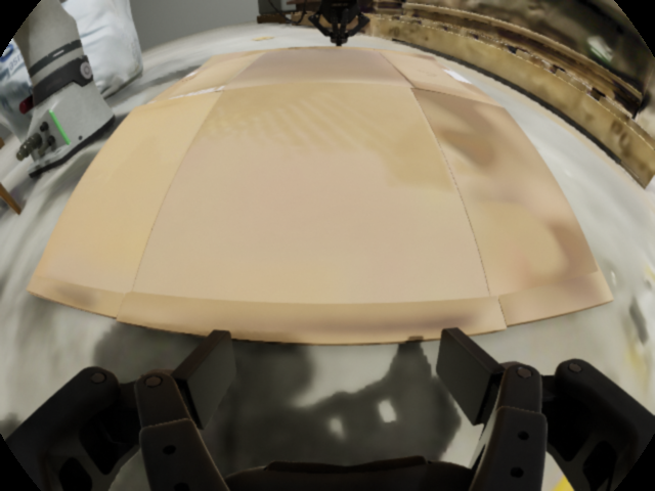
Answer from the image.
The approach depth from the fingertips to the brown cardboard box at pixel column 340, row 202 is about 0.05 m.
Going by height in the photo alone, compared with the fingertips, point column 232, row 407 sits lower.
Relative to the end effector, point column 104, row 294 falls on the left.
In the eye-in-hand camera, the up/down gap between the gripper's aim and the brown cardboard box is 0.06 m up.
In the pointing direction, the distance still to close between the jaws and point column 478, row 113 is 0.14 m.
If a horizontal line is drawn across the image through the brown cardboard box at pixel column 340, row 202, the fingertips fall below it.
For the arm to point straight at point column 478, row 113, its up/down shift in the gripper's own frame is 0.17 m up.
